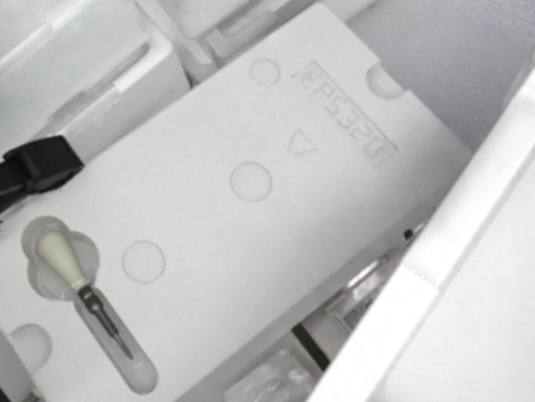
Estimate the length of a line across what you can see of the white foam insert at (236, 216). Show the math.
Real size ≈ 32.7 cm
Edge pixels: (24, 366), (413, 93)
Apparent size = sqrt((413 - 24)^2 + (366 - 93)^2) = 475 px
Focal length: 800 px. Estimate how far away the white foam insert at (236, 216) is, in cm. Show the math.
Depth = focal length * real size / apparent size = 800 * 32.7 / 475 = 55.1 cm
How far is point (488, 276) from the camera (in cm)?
29.3
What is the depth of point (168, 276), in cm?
52.9
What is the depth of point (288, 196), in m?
0.55
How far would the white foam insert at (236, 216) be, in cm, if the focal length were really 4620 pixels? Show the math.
Depth = focal length * real size / apparent size = 4620 * 32.7 / 475 = 318.1 cm
